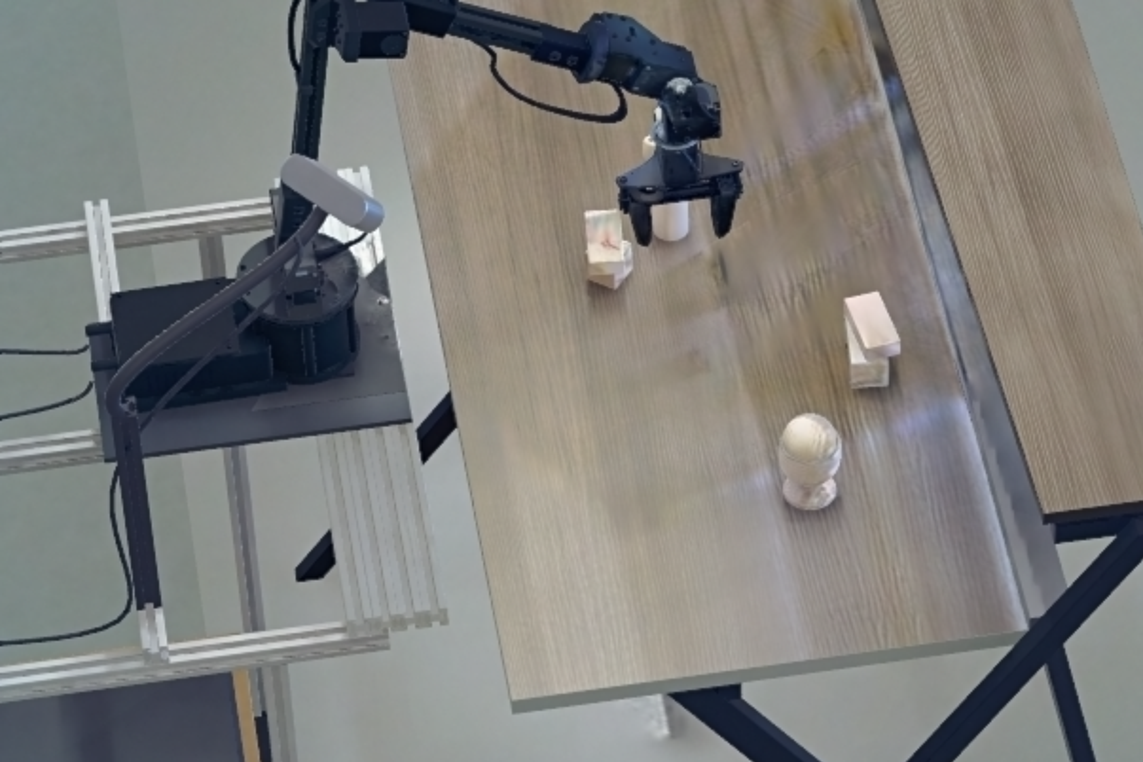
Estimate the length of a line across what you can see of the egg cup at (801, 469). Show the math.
Actual size ≈ 4.4 cm
Opposite edges: (780, 469), (837, 469)
Apparent size = 837 − 780 = 57 px
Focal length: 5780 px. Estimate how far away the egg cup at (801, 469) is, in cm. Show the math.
Distance from the camera = focal length × actual size / apparent size = 5780 × 4.4 / 57 = 446.2 cm
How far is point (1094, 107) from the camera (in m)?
4.654
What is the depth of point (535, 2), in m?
4.943
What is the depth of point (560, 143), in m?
4.822
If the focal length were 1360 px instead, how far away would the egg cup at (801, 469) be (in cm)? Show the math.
Distance from the camera = focal length × actual size / apparent size = 1360 × 4.4 / 57 = 105.0 cm
